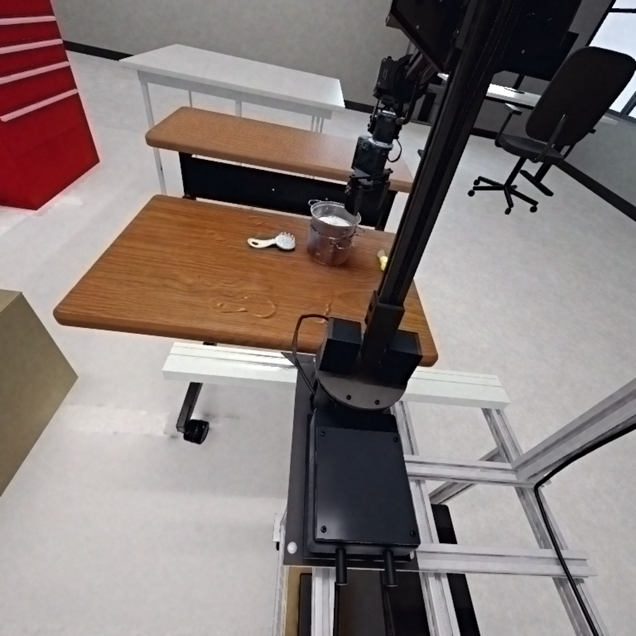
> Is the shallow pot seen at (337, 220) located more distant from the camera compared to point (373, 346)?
yep
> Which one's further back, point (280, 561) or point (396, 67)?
point (280, 561)
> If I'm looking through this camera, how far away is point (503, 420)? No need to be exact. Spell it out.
eighteen inches
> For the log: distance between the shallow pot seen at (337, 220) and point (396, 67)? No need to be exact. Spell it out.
twelve inches
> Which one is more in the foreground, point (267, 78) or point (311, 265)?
point (311, 265)
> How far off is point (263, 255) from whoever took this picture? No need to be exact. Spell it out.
twenty-five inches
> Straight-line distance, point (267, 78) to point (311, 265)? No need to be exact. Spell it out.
fifty-two inches
